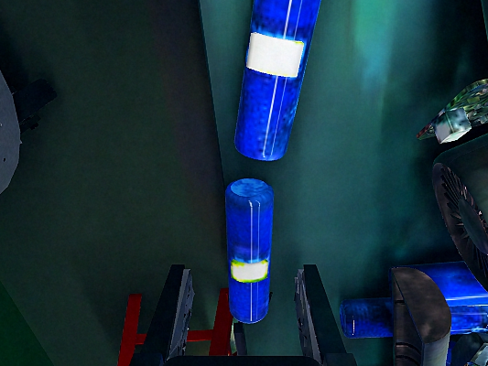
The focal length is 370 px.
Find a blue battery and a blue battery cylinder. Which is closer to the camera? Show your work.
Blue battery: at (285, 51), depth ≈ 9.7 cm
Blue battery cylinder: at (244, 306), depth ≈ 15.5 cm
Compare the depths: 9.7 < 15.5
Closer: blue battery
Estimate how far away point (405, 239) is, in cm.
15.6
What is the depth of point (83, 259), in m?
1.140
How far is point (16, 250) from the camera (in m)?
1.120
